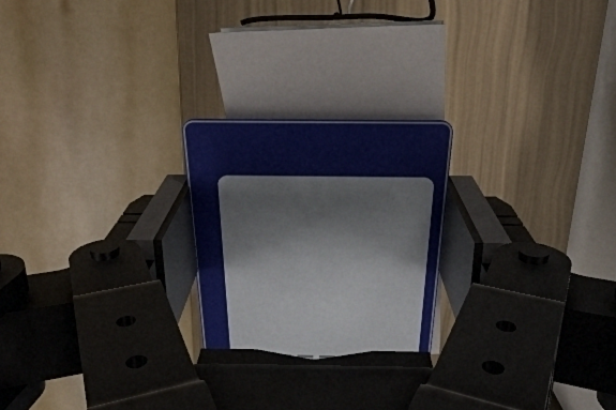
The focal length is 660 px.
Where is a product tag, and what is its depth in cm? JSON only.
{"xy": [271, 177], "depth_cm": 14.2}
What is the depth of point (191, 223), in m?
0.15
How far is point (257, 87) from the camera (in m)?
0.14
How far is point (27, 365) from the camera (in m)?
0.11
